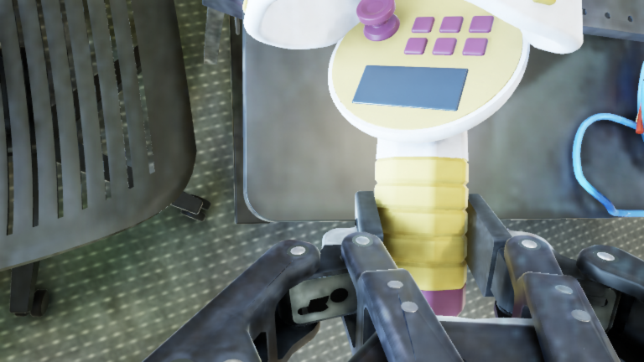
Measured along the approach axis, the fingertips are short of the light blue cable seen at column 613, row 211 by seventeen centimetres.
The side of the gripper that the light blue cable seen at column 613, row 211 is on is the right.
